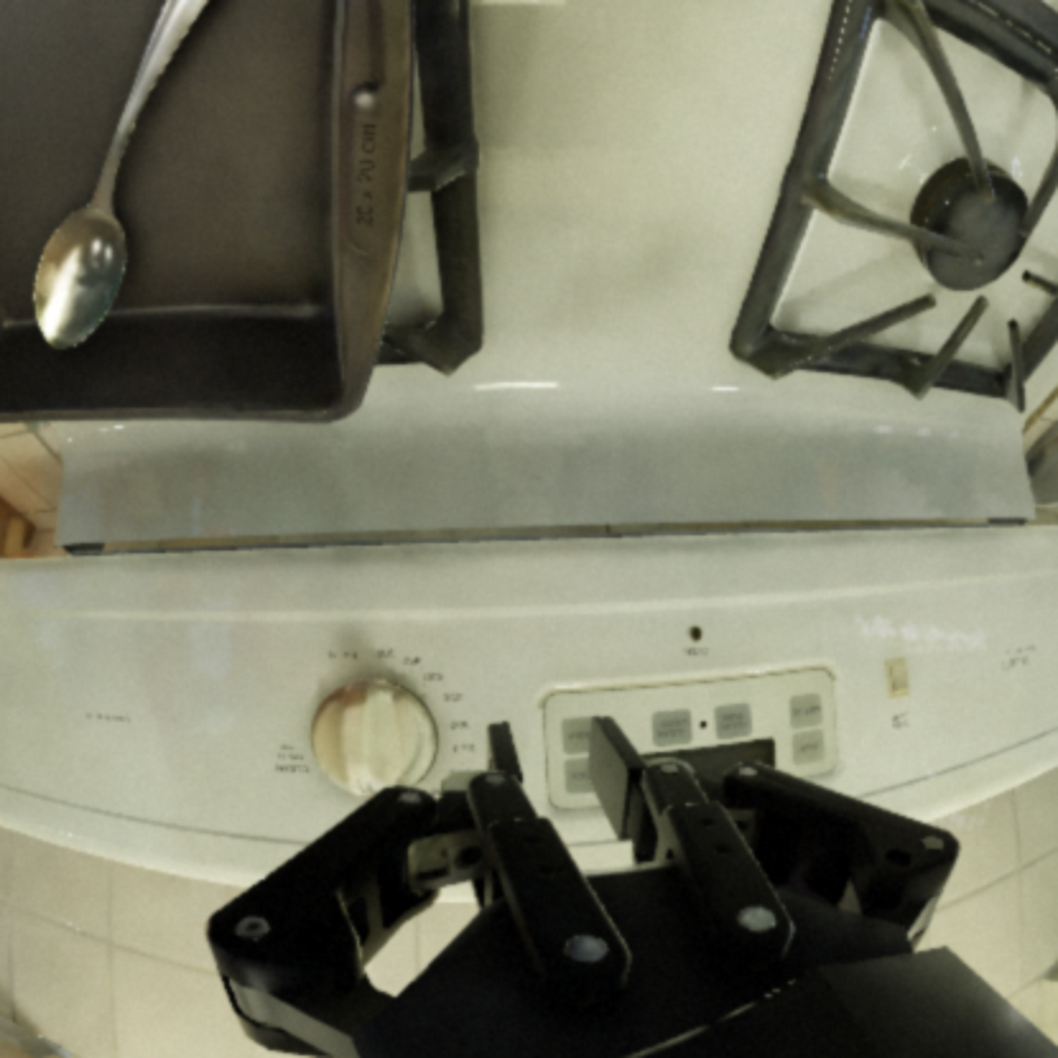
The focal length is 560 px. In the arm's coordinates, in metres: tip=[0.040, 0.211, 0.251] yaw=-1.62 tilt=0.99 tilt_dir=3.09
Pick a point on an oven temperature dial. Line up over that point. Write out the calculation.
Oven temperature dial: pixel (373, 753)
Spot straight below the gripper: (519, 304)
Offset right in the picture ≈ -0.060 m
Offset up in the picture ≈ -0.054 m
Picture right, in the arm's axes = (cos(yaw), sin(yaw)) = (cos(-1.62), sin(-1.62)) = (-0.049, -0.999)
Picture up, in the arm's axes = (-sin(yaw), cos(yaw)) = (0.999, -0.049)
Move = offset right × picture right + offset up × picture up = -0.060 × (-0.049, -0.999) + (-0.054) × (0.999, -0.049) = (-0.051, 0.063) m
Target = tip + move = (0.040, 0.211) + (-0.051, 0.063) = (-0.011, 0.274) m
Distance to move = √((-0.051)² + 0.063²) = 0.081 m
Lined up to begin with (within 0.02 m)? 0.081 ≥ 0.02, so no
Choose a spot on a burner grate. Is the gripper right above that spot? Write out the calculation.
Burner grate: pixel (760, 335)
Spot straight below the gripper: (519, 304)
Offset right in the picture ≈ 0.131 m
Offset up in the picture ≈ 0.001 m
Picture right, in the arm's axes = (cos(yaw), sin(yaw)) = (cos(-1.62), sin(-1.62)) = (-0.049, -0.999)
Picture up, in the arm's axes = (-sin(yaw), cos(yaw)) = (0.999, -0.049)
Move = offset right × picture right + offset up × picture up = 0.131 × (-0.049, -0.999) + 0.001 × (0.999, -0.049) = (-0.005, -0.131) m
Target = tip + move = (0.040, 0.211) + (-0.005, -0.131) = (0.035, 0.080) m
Distance to move = √((-0.005)² + (-0.131)²) = 0.131 m
Lined up (within 0.02 m)? 0.131 ≥ 0.02, so no
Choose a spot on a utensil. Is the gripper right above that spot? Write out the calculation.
Utensil: pixel (82, 284)
Spot straight below the gripper: (519, 304)
Offset right in the picture ≈ -0.191 m
Offset up in the picture ≈ 0.058 m
Picture right, in the arm's axes = (cos(yaw), sin(yaw)) = (cos(-1.62), sin(-1.62)) = (-0.049, -0.999)
Picture up, in the arm's axes = (-sin(yaw), cos(yaw)) = (0.999, -0.049)
Move = offset right × picture right + offset up × picture up = -0.191 × (-0.049, -0.999) + 0.058 × (0.999, -0.049) = (0.067, 0.188) m
Target = tip + move = (0.040, 0.211) + (0.067, 0.188) = (0.107, 0.399) m
Distance to move = √(0.067² + 0.188²) = 0.200 m
Lined up (within 0.02 m)? 0.200 ≥ 0.02, so no
